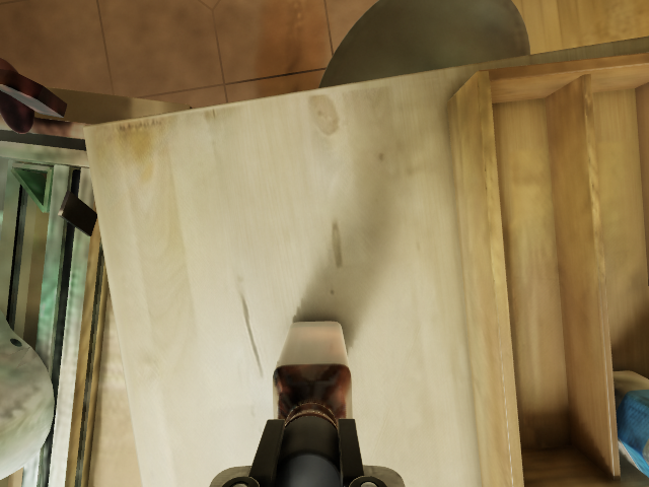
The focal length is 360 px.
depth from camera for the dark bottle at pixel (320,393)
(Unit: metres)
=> The depth is 0.163 m.
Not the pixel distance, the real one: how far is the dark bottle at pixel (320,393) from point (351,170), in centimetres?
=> roughly 16.0 cm
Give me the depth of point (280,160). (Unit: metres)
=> Approximately 0.264 m.
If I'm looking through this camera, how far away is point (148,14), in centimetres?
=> Estimated at 116.0 cm.
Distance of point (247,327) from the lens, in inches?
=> About 10.6 in from the camera.
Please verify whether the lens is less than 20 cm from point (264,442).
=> Yes
